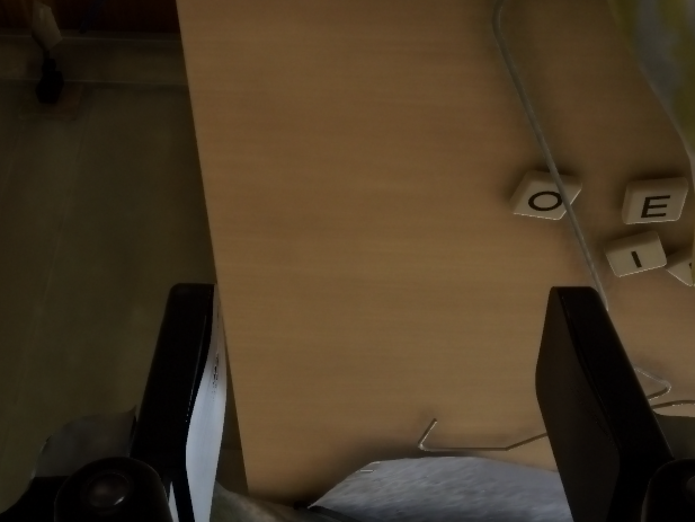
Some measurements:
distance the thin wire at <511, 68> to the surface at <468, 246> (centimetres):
9.3
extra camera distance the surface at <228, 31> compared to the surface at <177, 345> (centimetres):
11.6
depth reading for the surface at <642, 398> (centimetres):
10.9
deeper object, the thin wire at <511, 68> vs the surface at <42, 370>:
surface at <42, 370>
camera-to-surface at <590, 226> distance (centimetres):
30.5
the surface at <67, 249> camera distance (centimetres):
98.8
